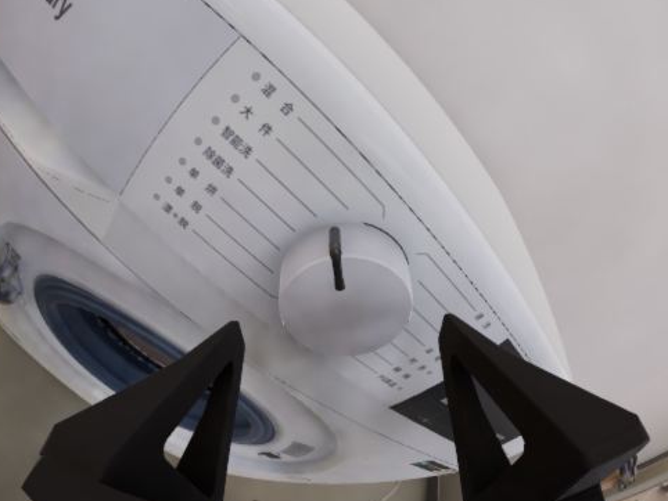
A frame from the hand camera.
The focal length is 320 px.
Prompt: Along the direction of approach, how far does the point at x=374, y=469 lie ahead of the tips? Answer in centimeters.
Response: Around 5.1 cm to go.

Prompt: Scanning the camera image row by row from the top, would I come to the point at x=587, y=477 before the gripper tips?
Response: No.

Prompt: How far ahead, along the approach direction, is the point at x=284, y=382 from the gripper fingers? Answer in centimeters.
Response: 3.6 cm more.

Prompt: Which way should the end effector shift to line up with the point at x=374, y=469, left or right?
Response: Right, judging by the image.

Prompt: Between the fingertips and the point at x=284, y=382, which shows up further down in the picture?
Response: The point at x=284, y=382 is further down in the picture.

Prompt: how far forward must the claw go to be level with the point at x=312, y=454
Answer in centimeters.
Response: 8.5 cm or so.

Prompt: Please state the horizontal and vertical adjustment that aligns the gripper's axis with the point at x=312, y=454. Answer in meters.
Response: It's 0.030 m left and 0.310 m down in the gripper's frame.

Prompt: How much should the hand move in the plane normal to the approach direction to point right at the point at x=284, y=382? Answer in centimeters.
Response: To line the gripper up with the point at x=284, y=382 in its own frame, it should move 3.3 cm left and 8.2 cm down.

